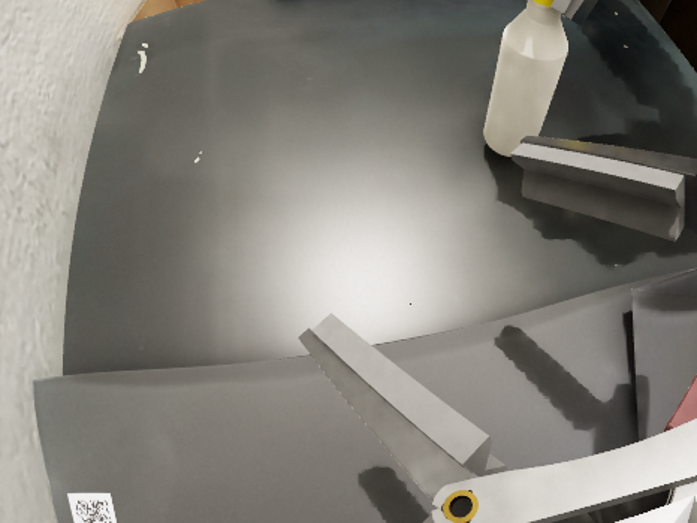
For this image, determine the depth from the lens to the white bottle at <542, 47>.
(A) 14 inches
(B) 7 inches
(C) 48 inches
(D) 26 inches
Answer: B
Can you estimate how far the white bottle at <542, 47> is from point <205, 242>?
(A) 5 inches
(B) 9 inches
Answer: B
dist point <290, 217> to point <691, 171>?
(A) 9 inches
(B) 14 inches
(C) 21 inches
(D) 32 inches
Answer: A
